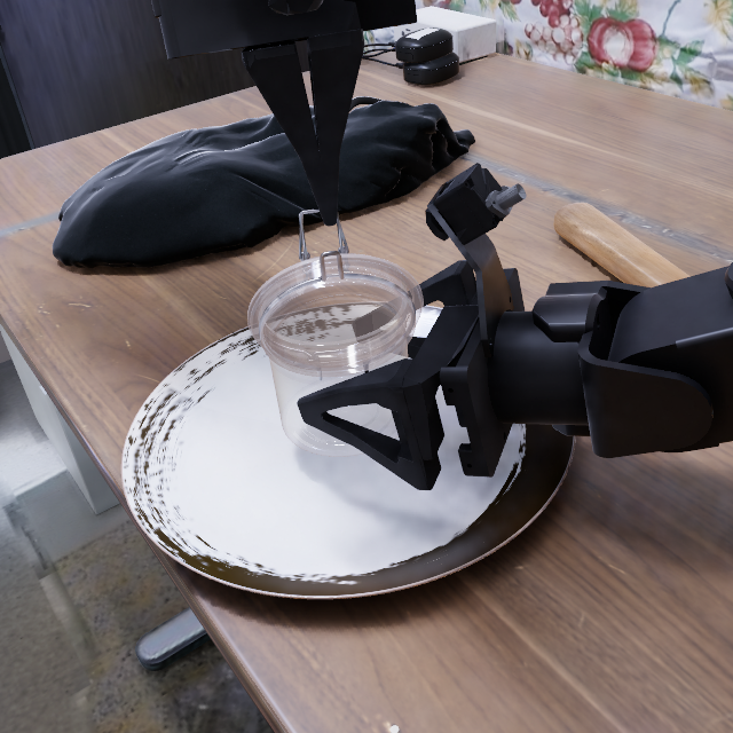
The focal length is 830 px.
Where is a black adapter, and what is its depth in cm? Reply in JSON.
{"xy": [418, 50], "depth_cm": 102.2}
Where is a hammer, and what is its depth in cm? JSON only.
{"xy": [613, 253], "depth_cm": 61.3}
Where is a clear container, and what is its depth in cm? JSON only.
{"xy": [333, 332], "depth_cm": 36.6}
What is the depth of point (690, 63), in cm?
90.8
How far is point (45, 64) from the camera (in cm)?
206.0
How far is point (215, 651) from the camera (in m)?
1.431
